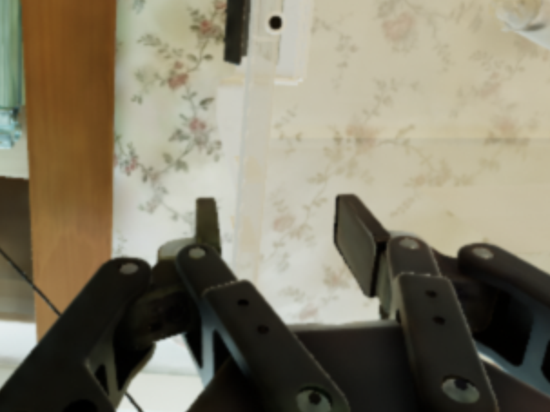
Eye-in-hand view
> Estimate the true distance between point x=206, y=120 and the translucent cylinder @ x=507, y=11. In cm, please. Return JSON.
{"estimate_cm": 31.2}
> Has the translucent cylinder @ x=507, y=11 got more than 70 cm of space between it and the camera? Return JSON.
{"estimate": false}
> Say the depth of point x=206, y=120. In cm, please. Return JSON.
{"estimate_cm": 45.0}
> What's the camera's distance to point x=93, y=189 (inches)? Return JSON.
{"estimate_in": 13.8}
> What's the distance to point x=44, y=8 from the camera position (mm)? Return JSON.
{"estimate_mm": 284}
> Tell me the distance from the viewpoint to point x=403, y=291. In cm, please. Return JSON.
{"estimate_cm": 10.8}
